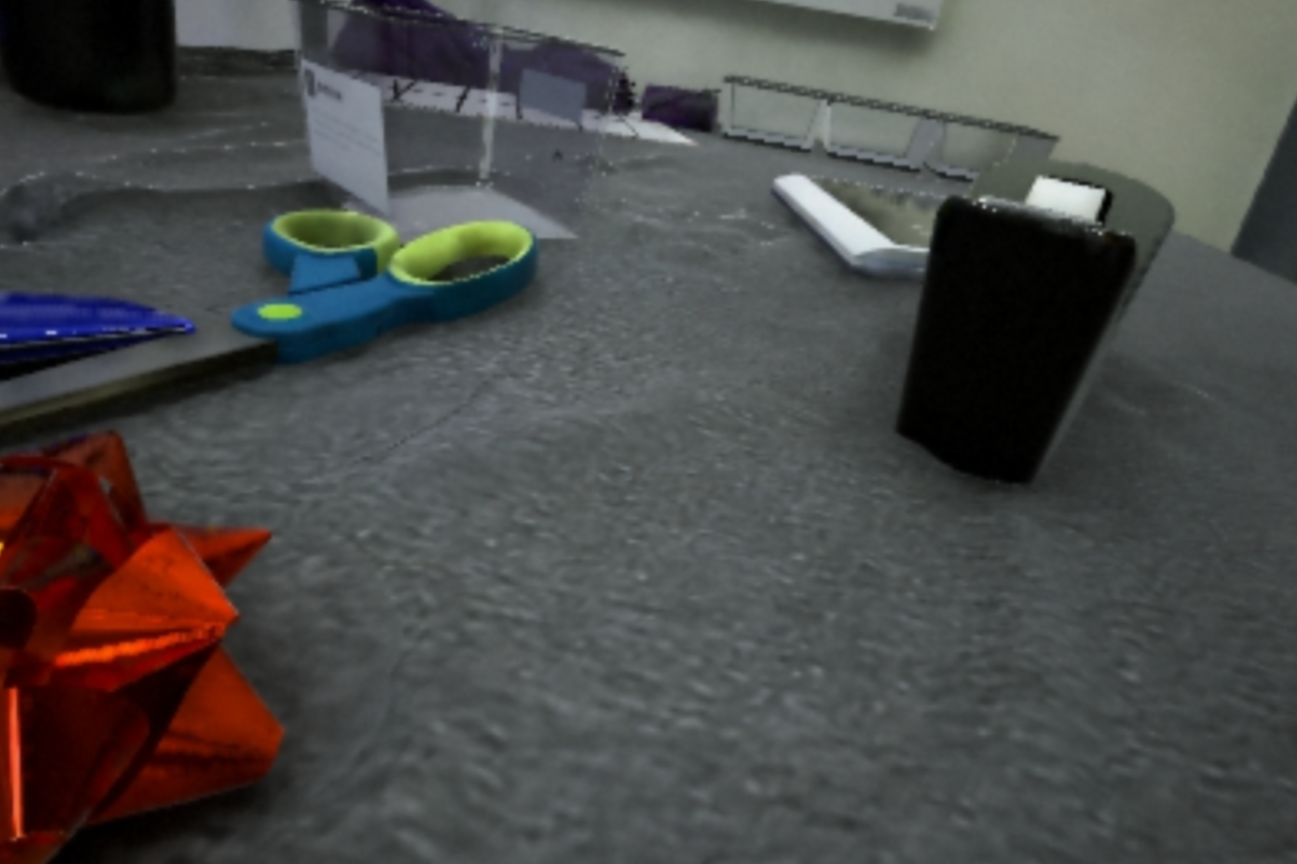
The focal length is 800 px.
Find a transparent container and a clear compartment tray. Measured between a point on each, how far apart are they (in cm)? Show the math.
Transparent container: at (395, 130), depth ≈ 27.1 cm
Clear compartment tray: at (792, 124), depth ≈ 78.8 cm
Gap across the image ≈ 26.7 cm
Depth gap = 78.8 - 27.1 = 51.7 cm
Straight-line distance = √(gap across the image² + depth gap²) = √(26.7² + 51.7²) = 58.2 cm
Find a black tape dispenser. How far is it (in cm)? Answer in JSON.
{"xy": [1063, 309], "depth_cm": 17.0}
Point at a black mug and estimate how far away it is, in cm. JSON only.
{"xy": [104, 11], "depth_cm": 39.7}
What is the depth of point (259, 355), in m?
0.18
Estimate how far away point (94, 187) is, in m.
0.26
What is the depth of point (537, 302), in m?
0.26
